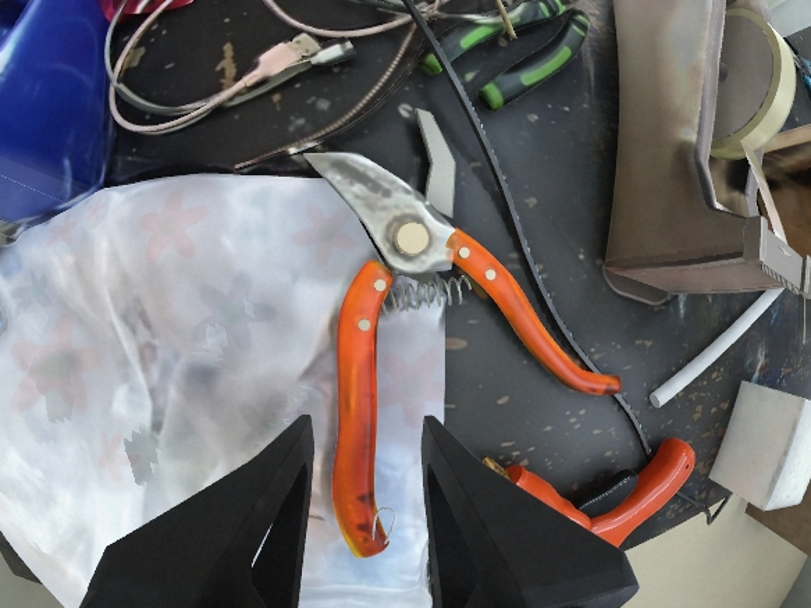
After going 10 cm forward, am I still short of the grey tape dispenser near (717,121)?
no
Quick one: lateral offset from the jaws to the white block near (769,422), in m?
right by 0.276 m
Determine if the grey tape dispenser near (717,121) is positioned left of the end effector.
no
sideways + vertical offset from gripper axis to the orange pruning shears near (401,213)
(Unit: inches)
right by 0.6 in, up by 2.1 in
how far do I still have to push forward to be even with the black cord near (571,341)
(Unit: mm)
67 mm
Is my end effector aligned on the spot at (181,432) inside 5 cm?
no
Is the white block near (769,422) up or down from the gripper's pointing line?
down
